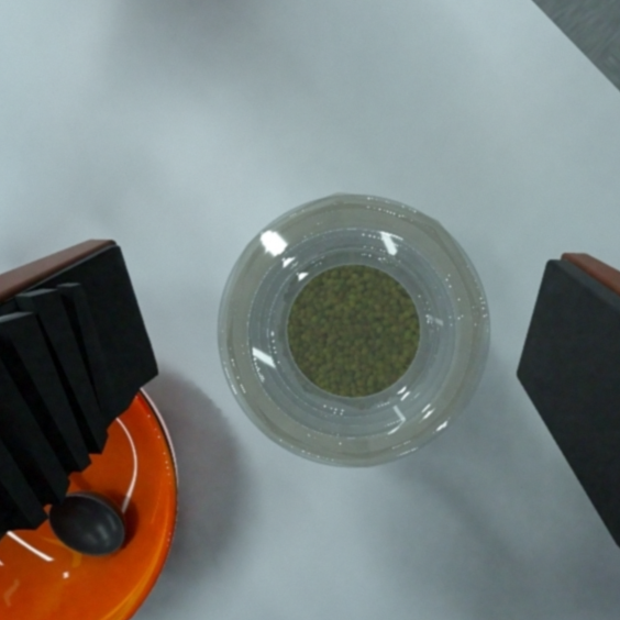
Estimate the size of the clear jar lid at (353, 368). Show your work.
Physical span ≈ 9.8 cm
Endpoints: (353, 194), (353, 468)
Span in the image = 468 − 194 = 274 px
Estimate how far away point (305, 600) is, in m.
0.28
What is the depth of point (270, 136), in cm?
28.2
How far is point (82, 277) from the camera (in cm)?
5.4
